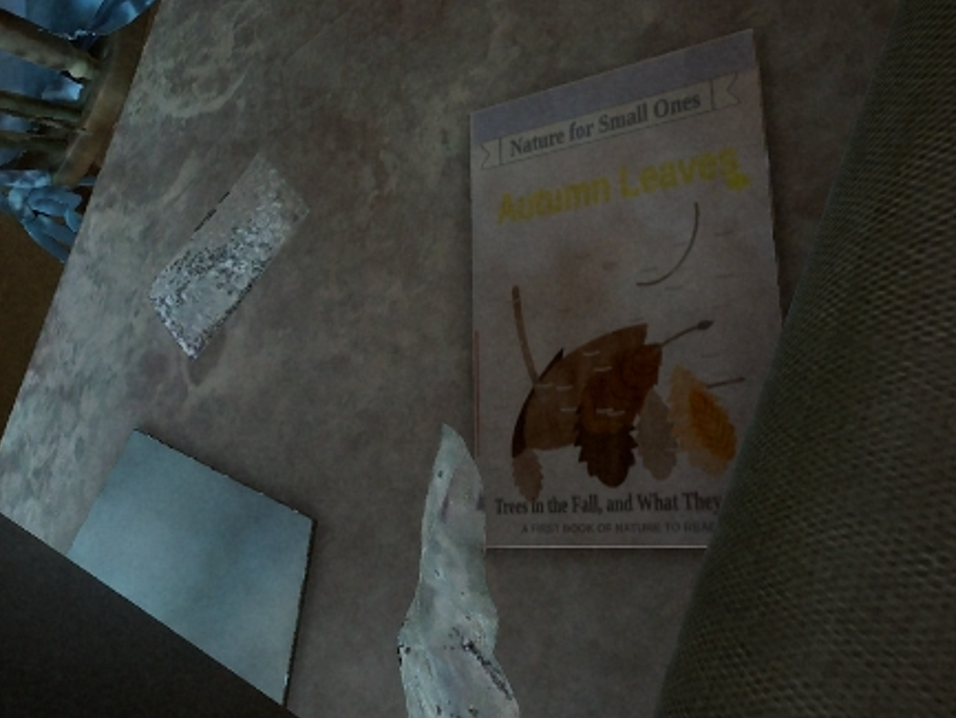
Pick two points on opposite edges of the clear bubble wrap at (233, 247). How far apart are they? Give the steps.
True span: about 12.6 cm
Edge pixels: (167, 328), (289, 179)
Apparent span = sqrt((289 - 167)^2 + (328 - 179)^2) = 193 px
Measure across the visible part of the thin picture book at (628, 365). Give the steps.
True span: about 23.3 cm
Edge pixels: (624, 66), (631, 547)
Apparent span = sqrt((631 - 624)^2 + (547 - 66)^2) = 481 px
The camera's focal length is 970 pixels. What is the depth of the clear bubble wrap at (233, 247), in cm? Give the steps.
Depth = focal length * true span / apparent span = 970 * 12.6 / 193 = 63.3 cm
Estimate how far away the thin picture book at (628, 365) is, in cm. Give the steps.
Depth = focal length * true span / apparent span = 970 * 23.3 / 481 = 47.0 cm
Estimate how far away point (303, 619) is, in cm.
52.7
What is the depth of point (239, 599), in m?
0.55
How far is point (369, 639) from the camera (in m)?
0.50
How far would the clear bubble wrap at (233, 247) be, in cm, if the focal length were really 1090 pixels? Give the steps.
Depth = focal length * true span / apparent span = 1090 * 12.6 / 193 = 71.2 cm
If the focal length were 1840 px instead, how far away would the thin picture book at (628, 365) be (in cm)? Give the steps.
Depth = focal length * true span / apparent span = 1840 * 23.3 / 481 = 89.1 cm
